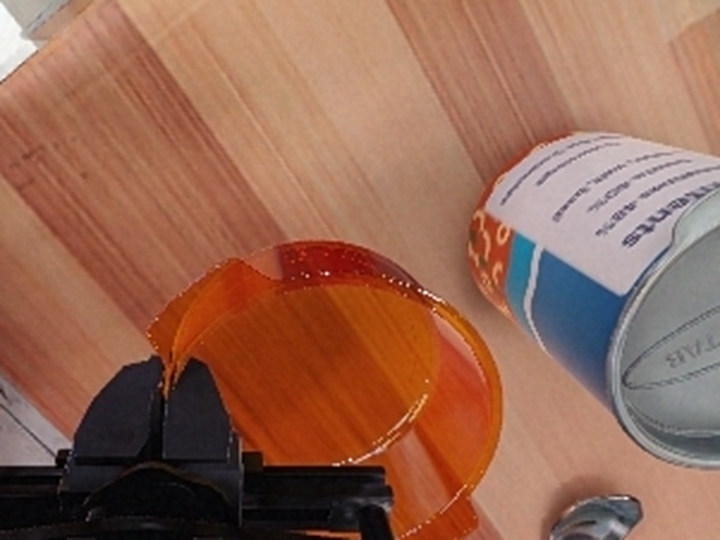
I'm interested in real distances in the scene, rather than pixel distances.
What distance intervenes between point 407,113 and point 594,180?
0.182 ft

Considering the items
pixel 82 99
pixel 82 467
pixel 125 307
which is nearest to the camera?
pixel 82 467

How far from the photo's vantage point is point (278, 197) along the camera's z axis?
7.66 inches

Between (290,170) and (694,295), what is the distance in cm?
10.7

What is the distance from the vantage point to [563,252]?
0.163 meters

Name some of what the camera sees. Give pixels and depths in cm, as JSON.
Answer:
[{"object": "spoon", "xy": [592, 529], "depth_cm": 26.8}]

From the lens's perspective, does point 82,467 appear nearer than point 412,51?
Yes

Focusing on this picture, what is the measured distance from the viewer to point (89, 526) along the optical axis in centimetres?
9.6

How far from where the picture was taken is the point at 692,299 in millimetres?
149

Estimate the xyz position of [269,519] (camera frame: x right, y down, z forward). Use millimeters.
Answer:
(-21, 52, 122)

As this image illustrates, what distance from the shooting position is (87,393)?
20.1cm

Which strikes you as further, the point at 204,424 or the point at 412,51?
the point at 412,51

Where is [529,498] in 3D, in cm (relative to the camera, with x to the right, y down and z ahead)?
(6.1, 9.2, 25.9)

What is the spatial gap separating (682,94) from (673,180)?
0.072 metres

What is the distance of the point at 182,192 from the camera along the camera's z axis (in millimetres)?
187

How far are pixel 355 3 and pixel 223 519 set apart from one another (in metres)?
0.142

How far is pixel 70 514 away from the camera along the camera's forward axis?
108mm

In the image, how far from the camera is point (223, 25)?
175 mm
